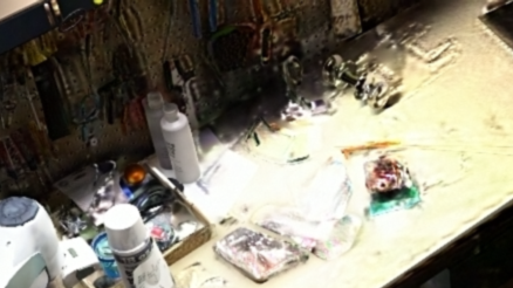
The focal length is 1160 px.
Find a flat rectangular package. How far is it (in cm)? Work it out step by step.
Pixel: (255, 261)
Edges: (215, 243), (290, 268)
Span in pixels = √((290 − 215)² + (268 − 243)²) = 79 px
Real span ≈ 14.9 cm
Distance from the camera = focal length × real span / span in pixels = 1160 × 14.9 / 79 = 218.8 cm
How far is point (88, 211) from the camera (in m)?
2.17
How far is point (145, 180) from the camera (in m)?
2.27
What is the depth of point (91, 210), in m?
2.17
